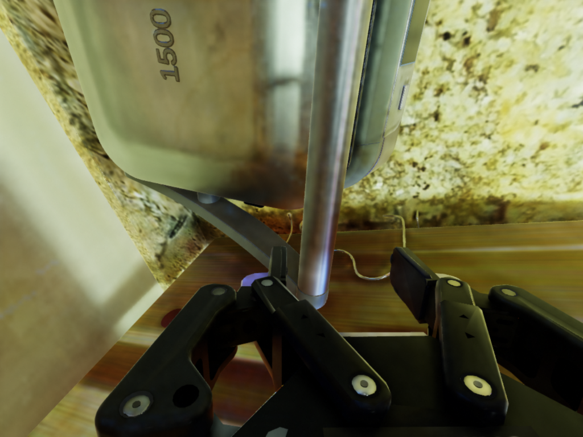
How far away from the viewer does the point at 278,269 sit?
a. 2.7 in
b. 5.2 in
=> b. 5.2 in
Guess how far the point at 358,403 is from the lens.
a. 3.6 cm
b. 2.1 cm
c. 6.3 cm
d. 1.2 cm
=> c. 6.3 cm
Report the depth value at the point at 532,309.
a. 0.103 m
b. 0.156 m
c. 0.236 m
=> a. 0.103 m
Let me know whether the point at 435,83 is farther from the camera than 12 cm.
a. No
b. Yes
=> b. Yes
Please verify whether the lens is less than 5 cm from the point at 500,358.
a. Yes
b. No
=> b. No
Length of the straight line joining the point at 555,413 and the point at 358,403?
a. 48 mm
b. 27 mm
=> a. 48 mm
